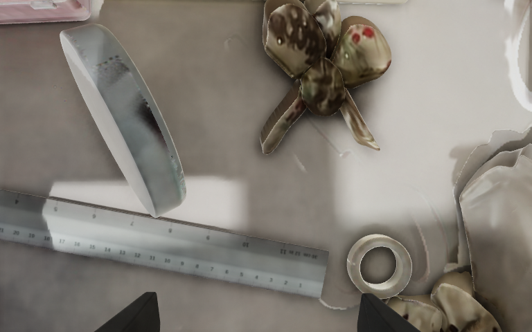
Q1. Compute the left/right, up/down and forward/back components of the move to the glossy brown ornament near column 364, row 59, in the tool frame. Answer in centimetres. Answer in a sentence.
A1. Using the gripper's own axes, the move from the fingertips to the glossy brown ornament near column 364, row 59 is 6.9 cm to the right, 5.5 cm up and 16.2 cm forward.

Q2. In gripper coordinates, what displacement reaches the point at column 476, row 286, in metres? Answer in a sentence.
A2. In the gripper's frame, the offset from the fingertips to the point at column 476, row 286 is 0.135 m to the right, 0.076 m down and 0.095 m forward.

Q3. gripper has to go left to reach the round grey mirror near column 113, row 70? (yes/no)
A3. yes

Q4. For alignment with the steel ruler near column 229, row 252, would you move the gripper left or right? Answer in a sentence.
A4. The steel ruler near column 229, row 252 is positioned to the gripper's left.

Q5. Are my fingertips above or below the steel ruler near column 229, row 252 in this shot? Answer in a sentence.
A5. In the shot, the fingertips are below the steel ruler near column 229, row 252.

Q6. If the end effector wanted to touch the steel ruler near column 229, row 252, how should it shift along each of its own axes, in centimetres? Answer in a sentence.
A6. The TCP reaches the steel ruler near column 229, row 252 after a tool-frame translation of 2.1 cm to the left, 6.4 cm down and 11.6 cm forward.

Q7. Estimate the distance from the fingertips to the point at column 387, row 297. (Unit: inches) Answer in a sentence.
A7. The gap between the jaw tips and the point at column 387, row 297 is about 6.1 in.

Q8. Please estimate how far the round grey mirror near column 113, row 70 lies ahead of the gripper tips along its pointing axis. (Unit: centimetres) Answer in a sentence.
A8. The forward offset of the round grey mirror near column 113, row 70 from the gripper's fingertips along the tool axis is 6.5 cm.

